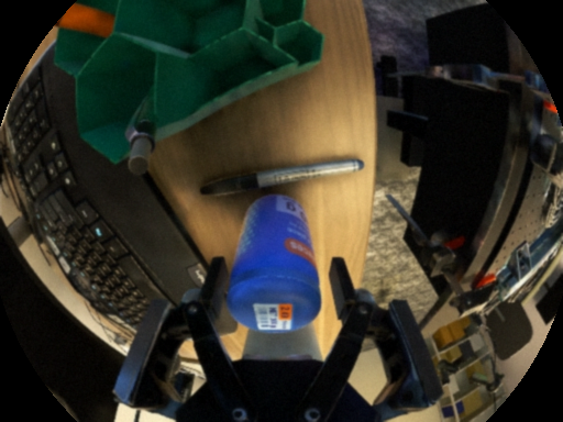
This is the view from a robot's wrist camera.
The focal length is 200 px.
Query: Depth of the blue gum bottle at column 277, row 303 from the viewer? Answer in centimetres. Number only.
Result: 9.4
Query: Compute the depth of the spot at column 355, row 118 in camera coordinates. Answer in centimetres. Number only.
Result: 13.8
Query: Can you tell how far the ballpoint pen at column 135, row 135 is from the camera? Answer in centimetres. Number only.
Result: 4.5
